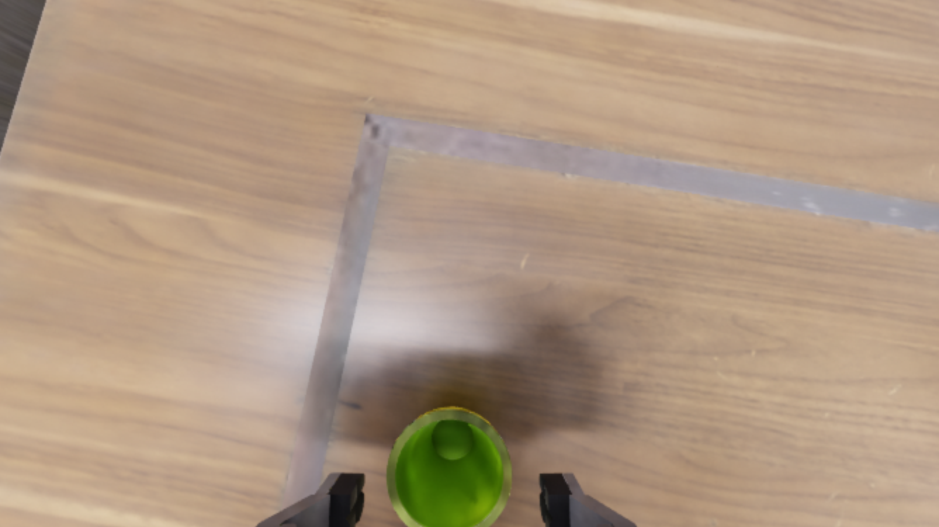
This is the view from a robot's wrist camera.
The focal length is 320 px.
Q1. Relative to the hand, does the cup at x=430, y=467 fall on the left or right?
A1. left

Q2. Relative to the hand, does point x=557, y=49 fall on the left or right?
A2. right

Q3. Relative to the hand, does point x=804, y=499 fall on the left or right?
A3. right

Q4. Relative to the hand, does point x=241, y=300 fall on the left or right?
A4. left

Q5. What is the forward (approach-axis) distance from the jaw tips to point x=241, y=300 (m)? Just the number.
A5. 0.033

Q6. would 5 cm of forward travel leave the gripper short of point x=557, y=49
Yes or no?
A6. No

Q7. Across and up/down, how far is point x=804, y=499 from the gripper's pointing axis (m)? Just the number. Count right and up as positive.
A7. 0.197, -0.030

